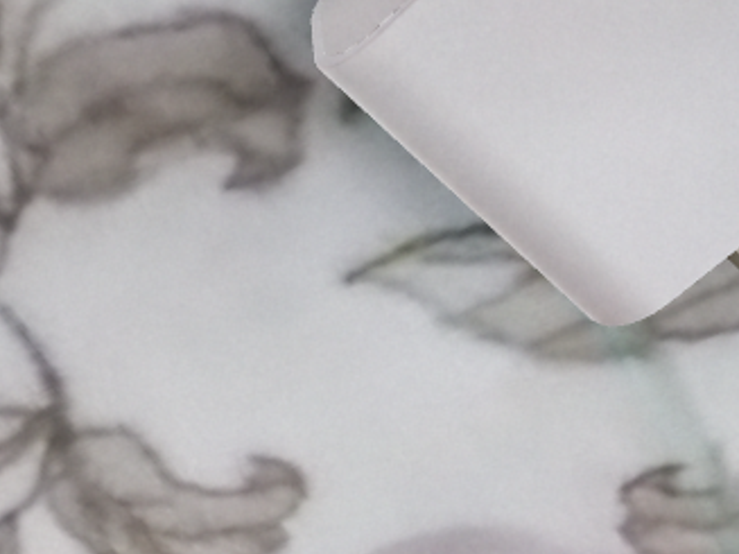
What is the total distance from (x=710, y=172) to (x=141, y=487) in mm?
90

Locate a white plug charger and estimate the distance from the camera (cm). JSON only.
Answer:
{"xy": [613, 55], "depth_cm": 14.0}

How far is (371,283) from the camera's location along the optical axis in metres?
0.18

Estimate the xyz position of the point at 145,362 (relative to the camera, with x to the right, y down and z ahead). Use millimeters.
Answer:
(-28, 11, 188)

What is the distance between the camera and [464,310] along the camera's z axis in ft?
0.62

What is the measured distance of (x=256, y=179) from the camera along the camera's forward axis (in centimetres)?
17.7

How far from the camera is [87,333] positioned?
186mm

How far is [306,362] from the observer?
19.0 centimetres

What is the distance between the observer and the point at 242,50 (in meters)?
0.17

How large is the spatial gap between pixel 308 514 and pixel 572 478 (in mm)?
36

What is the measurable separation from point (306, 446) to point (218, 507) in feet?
0.05

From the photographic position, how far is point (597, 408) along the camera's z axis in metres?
0.20

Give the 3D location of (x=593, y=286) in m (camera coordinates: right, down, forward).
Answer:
(0.023, 0.001, 0.154)

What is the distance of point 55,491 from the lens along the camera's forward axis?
0.20 meters
